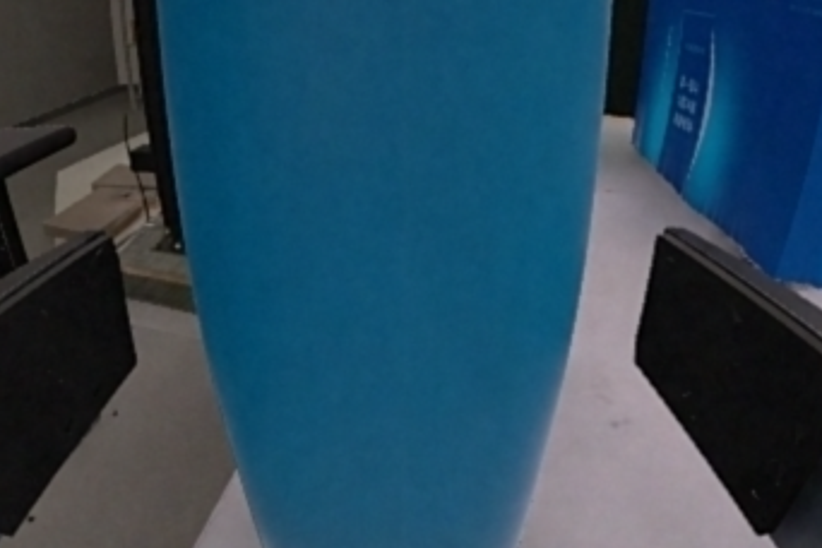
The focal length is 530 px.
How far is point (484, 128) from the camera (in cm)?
3.4
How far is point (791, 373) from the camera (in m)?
0.04
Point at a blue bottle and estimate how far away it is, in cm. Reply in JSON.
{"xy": [354, 205], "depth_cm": 3.6}
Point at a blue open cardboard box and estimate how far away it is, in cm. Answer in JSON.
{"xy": [801, 109], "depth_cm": 20.3}
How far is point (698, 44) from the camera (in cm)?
30.6
